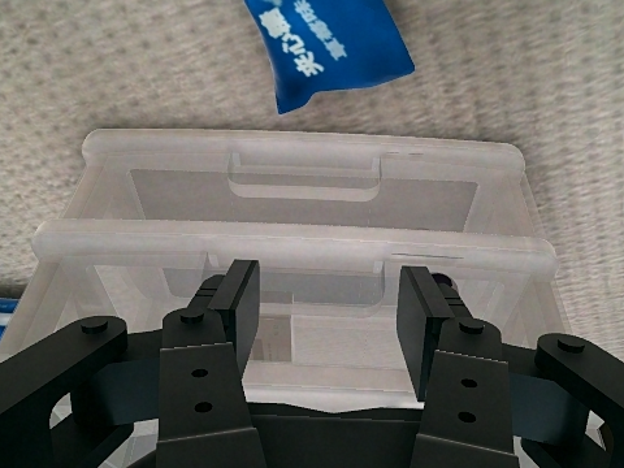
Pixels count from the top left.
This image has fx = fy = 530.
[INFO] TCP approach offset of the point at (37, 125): 12.1 cm
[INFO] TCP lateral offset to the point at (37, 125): left: 14.2 cm
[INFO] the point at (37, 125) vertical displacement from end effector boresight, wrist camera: up: 3.9 cm
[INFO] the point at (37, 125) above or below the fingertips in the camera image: above
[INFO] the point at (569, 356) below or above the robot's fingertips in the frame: below
